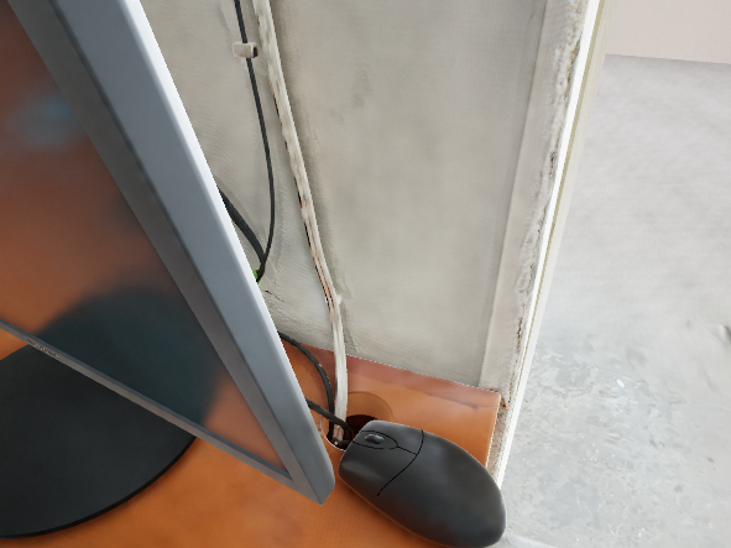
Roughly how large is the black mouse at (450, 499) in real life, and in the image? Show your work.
True size ≈ 11.1 cm
Endpoints: (355, 436), (503, 535)
Size in the image = sqrt((503 - 355)^2 + (535 - 436)^2) = 178 px
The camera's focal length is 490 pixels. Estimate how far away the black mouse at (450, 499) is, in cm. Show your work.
Depth = focal length * true size / size in the image = 490 * 11.1 / 178 = 30.6 cm
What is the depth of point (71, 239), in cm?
16.7
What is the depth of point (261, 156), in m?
0.344
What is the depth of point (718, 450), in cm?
122.7
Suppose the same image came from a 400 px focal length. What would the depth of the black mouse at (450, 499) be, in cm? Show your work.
Depth = focal length * true size / size in the image = 400 * 11.1 / 178 = 24.9 cm
